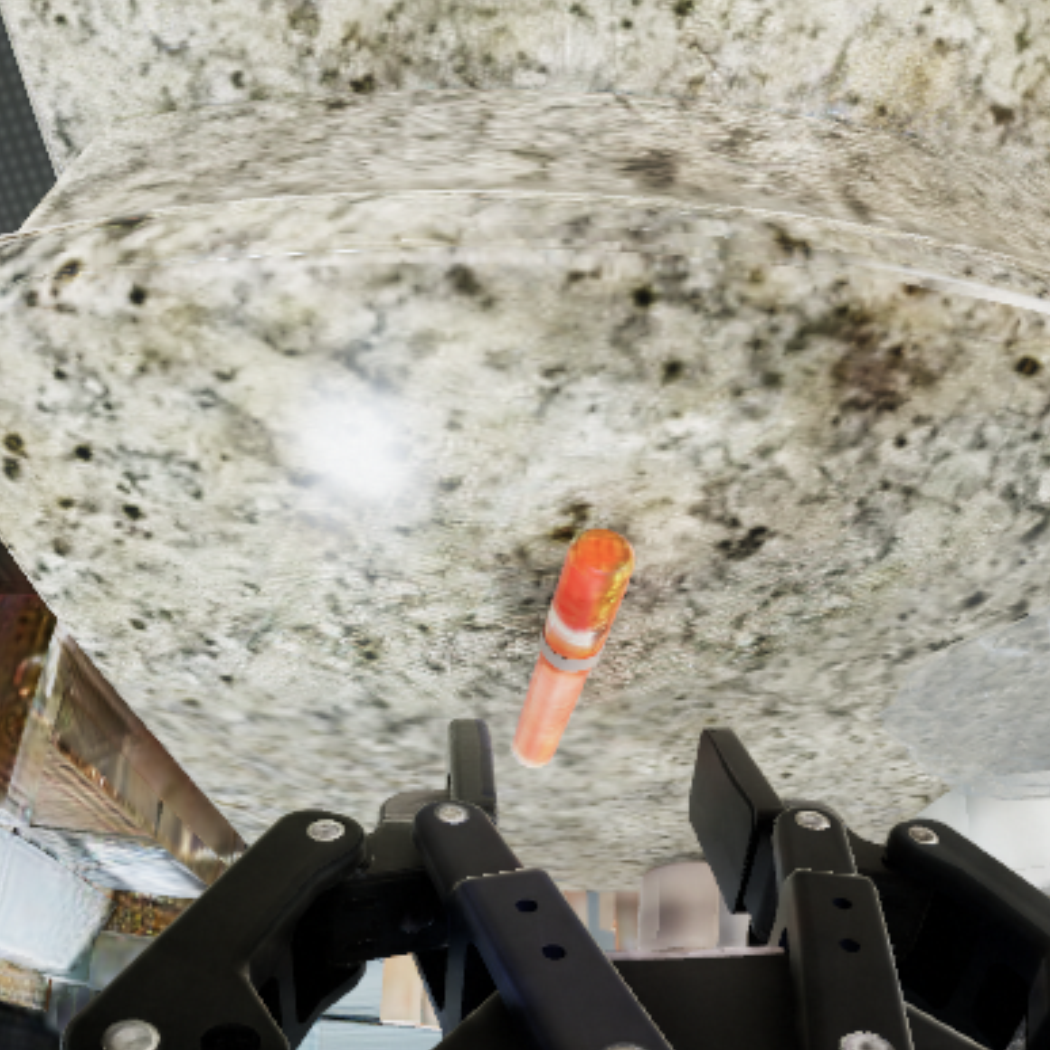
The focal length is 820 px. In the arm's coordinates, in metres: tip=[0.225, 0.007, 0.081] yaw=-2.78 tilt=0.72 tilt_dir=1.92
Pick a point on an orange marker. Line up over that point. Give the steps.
Orange marker: at (543, 706)
Spot straight below the gripper: (575, 501)
Offset right in the image ≈ 0.002 m
Offset up in the image ≈ -0.081 m
Image right, in the arm's axes = (cos(yaw), sin(yaw)) = (cos(-2.78), sin(-2.78)) = (-0.935, -0.354)
Image up, in the arm's axes = (-sin(yaw), cos(yaw)) = (0.354, -0.935)
Move = offset right × image right + offset up × image up = 0.002 × (-0.935, -0.354) + (-0.081) × (0.354, -0.935) = (-0.031, 0.075) m
New position = tip + move = (0.225, 0.007) + (-0.031, 0.075) = (0.194, 0.082) m
Distance to move = √((-0.031)² + 0.075²) = 0.081 m
Lined up before moving (within 0.02 m)? 0.081 ≥ 0.02, so no
